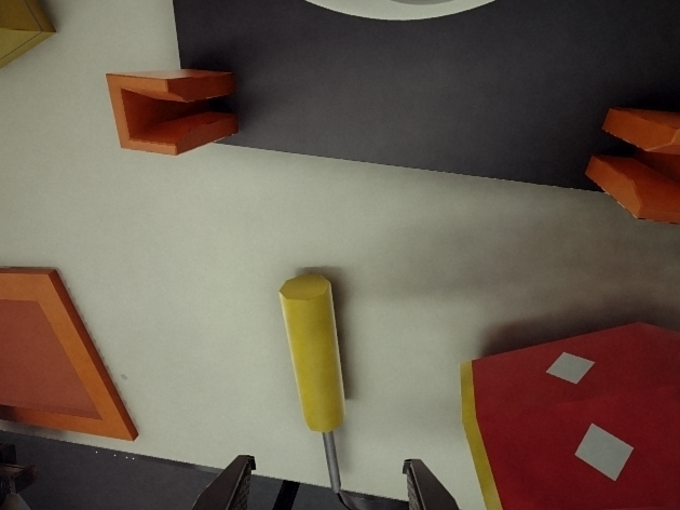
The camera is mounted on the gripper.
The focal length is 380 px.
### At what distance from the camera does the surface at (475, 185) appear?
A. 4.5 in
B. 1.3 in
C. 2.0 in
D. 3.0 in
A.

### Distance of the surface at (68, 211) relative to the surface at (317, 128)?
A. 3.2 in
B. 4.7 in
B.

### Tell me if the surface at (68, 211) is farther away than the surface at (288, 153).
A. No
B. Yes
B.

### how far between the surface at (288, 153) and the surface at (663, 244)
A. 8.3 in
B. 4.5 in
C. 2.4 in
B.

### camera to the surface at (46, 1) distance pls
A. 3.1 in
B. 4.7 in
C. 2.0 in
B.

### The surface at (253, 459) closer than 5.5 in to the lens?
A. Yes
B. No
A.

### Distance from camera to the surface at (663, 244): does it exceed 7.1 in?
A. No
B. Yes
A.

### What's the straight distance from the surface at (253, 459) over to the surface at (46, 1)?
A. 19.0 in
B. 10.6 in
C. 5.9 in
C.

